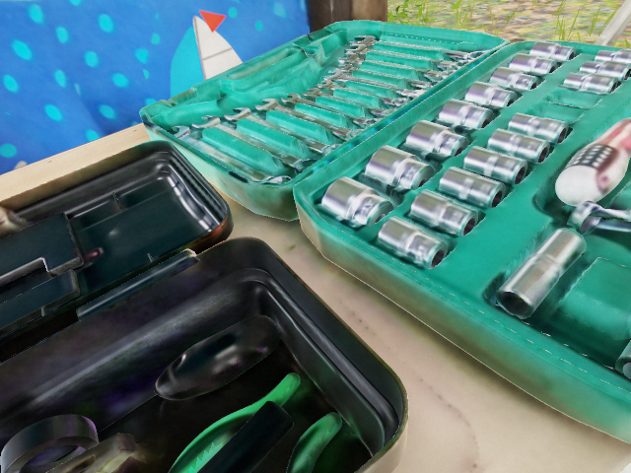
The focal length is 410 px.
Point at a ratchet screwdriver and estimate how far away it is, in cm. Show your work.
Location: (591, 175)
Edge pixels: (585, 145), (616, 186)
Apparent span = sqrt((616 - 585)**2 + (186 - 145)**2) = 51 px
True span ~ 3.5 cm
Distance from the camera = focal length * true span / apparent span = 410 * 3.5 / 51 = 28.1 cm
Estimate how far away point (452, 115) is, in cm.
36.6
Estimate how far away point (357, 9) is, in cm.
63.5
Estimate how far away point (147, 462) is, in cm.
20.4
